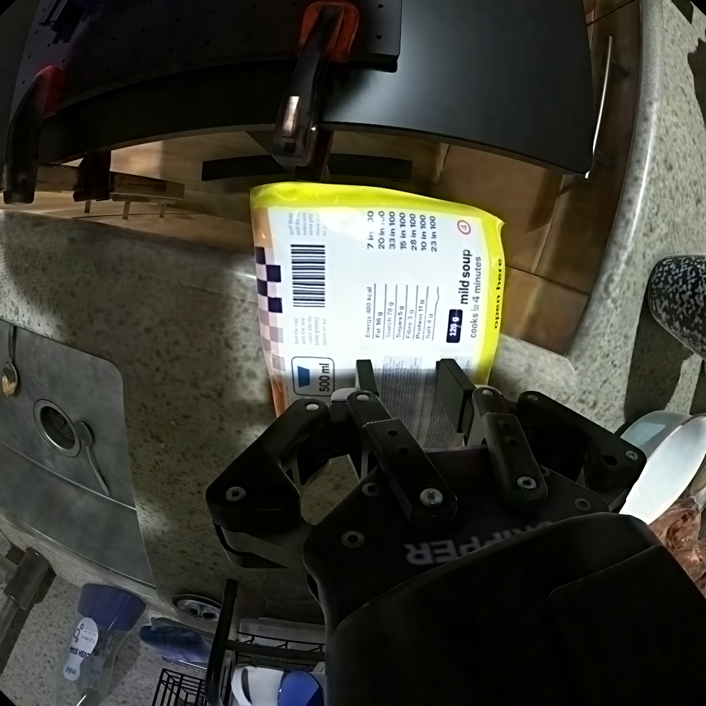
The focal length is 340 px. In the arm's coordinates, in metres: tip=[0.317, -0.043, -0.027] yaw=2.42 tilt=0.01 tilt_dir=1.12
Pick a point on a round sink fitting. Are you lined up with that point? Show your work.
Round sink fitting: pixel (191, 606)
Going straight down, the gripper lands at: (402, 371)
Error right in the picture ≈ -0.245 m
Error up in the picture ≈ -0.375 m
Picture right, in the arm's axes = (cos(yaw), sin(yaw)) = (cos(2.42), sin(2.42)) = (-0.751, 0.661)
Picture up, in the arm's axes = (-sin(yaw), cos(yaw)) = (-0.661, -0.751)
Move = error right × picture right + error up × picture up = -0.245 × (-0.751, 0.661) + (-0.375) × (-0.661, -0.751) = (0.432, 0.120) m
Goal = tip + move = (0.317, -0.043) + (0.432, 0.120) = (0.749, 0.077) m
Length of the move = √(0.432² + 0.120²) = 0.448 m
Lined up (within 0.02 m)? 0.448 ≥ 0.02, so no
